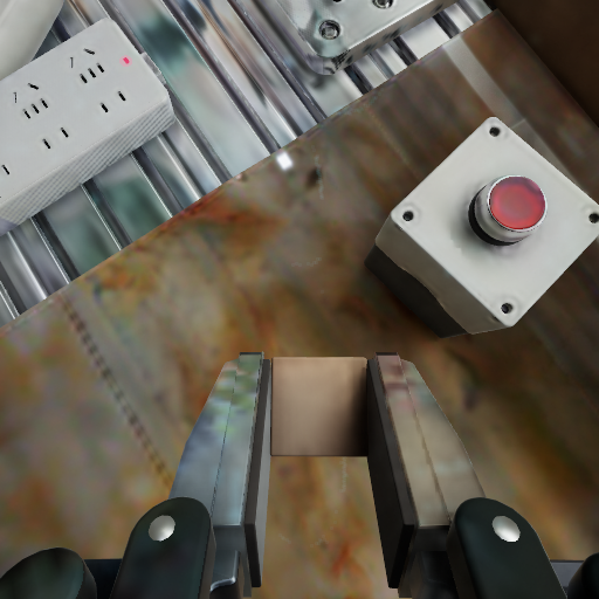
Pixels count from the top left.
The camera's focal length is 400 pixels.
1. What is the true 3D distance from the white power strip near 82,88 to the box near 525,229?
Approximately 26.9 cm
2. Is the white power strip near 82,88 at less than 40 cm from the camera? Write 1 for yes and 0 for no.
1
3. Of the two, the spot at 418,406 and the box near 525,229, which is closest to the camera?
The spot at 418,406
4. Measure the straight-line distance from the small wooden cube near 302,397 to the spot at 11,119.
Approximately 28.2 cm
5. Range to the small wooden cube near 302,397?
Approximately 8.1 cm
